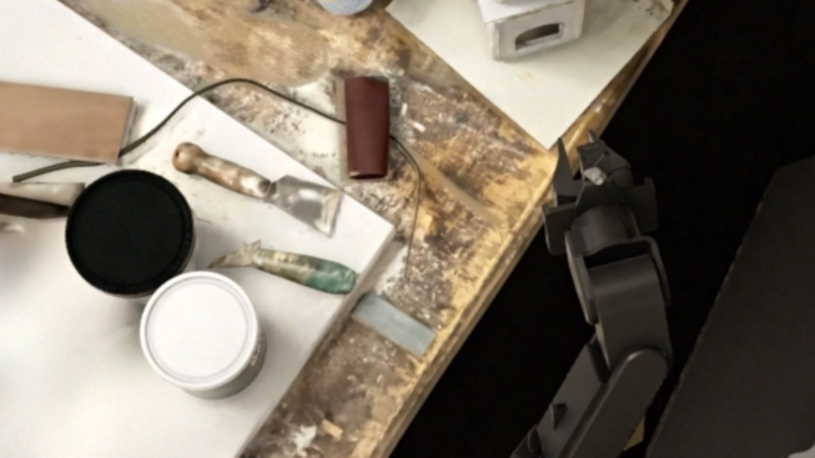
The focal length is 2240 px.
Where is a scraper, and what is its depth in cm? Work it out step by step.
Pixel: (312, 195)
Edges: (171, 161), (334, 213)
Span in the image = √((334 − 171)² + (213 − 161)²) = 171 px
Physical span ≈ 17.5 cm
Depth = focal length × physical span / span in the image = 2240 × 17.5 / 171 = 229.2 cm
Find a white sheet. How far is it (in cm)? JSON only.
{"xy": [622, 9], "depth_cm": 241.0}
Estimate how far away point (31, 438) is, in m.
2.23
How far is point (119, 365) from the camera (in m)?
2.25
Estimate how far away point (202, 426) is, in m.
2.24
